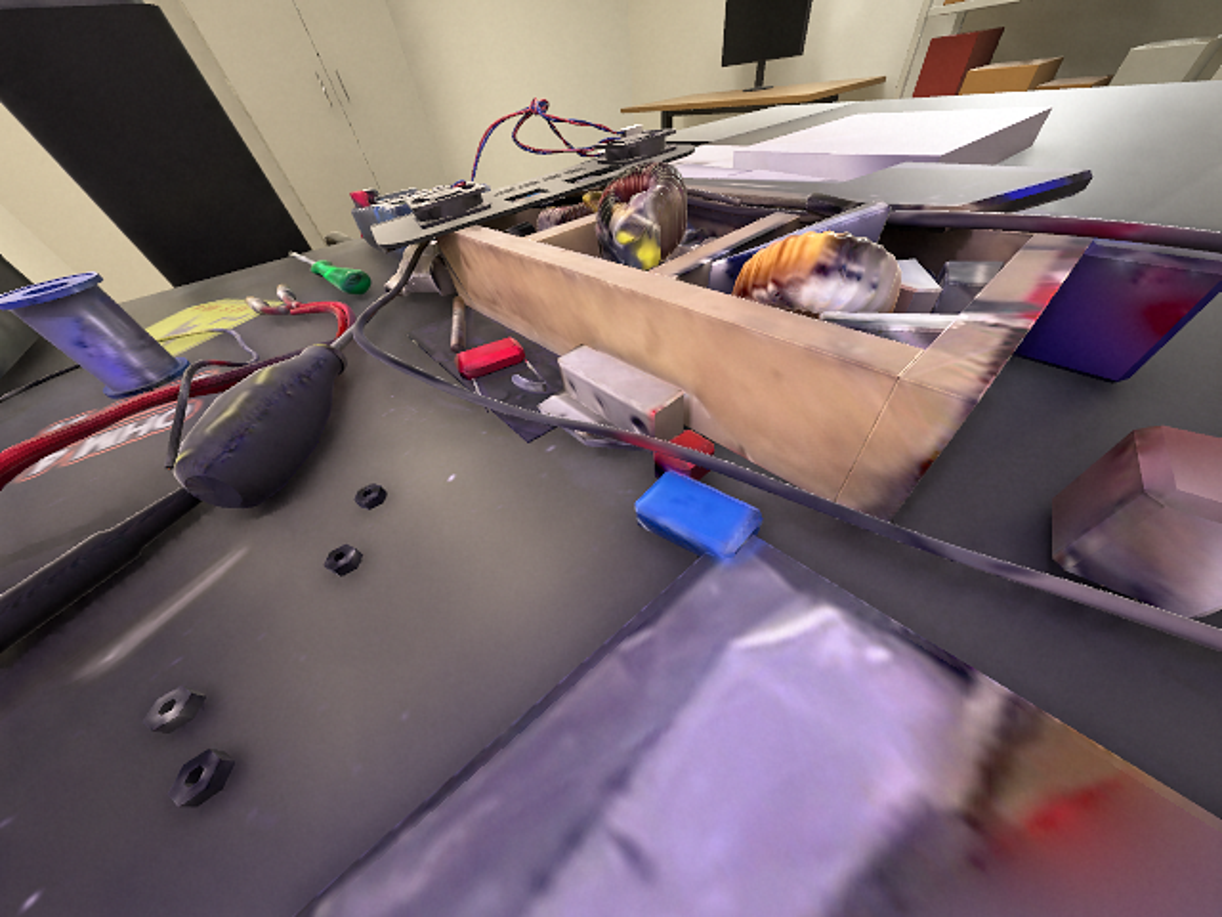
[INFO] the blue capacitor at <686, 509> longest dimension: 30 millimeters.
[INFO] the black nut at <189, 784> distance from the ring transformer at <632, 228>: 197 millimeters.
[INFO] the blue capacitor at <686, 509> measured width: 19 millimeters.
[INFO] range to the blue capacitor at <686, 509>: 100 millimeters.
